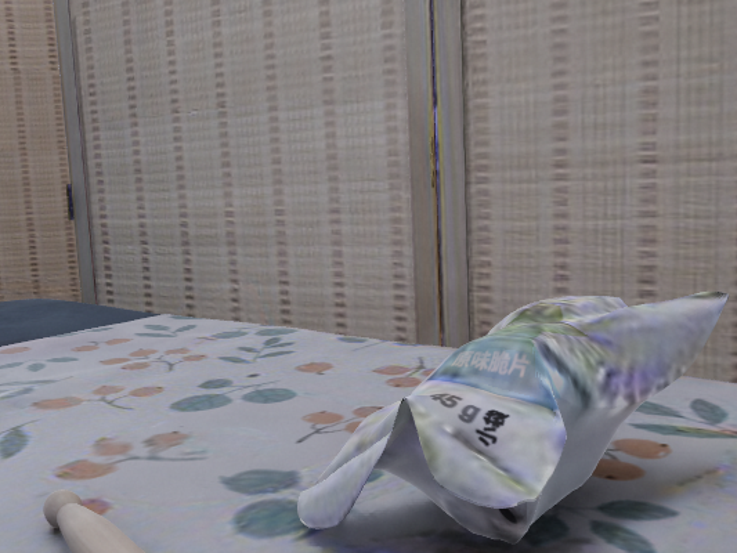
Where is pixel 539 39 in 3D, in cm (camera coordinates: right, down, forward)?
(13.9, -19.2, 60.8)

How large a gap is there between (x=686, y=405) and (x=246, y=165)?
0.52 meters

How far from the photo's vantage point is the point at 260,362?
0.53 m

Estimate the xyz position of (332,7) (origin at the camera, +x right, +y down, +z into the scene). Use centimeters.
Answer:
(-3.4, -25.1, 69.5)

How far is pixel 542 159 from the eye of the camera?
621 mm

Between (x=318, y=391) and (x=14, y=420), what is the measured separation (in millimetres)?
174

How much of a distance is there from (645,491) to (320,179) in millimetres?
498

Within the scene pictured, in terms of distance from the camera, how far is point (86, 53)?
34.25 inches

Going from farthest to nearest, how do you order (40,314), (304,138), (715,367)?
1. (40,314)
2. (304,138)
3. (715,367)

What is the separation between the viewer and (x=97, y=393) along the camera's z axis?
47.0cm

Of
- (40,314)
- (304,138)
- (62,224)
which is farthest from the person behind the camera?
(62,224)

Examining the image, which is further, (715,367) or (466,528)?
(715,367)

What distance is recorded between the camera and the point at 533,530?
265 millimetres

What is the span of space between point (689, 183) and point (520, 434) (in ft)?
1.40

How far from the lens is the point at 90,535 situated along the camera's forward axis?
9.48 inches

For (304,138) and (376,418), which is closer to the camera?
(376,418)

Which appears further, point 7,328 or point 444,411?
point 7,328

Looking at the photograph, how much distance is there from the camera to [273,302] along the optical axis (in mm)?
780

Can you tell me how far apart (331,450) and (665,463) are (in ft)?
0.48

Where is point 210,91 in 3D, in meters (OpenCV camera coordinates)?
(-0.166, -0.195, 0.782)

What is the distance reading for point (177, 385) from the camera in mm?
479

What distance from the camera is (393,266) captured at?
703mm

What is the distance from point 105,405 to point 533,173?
38.4 cm
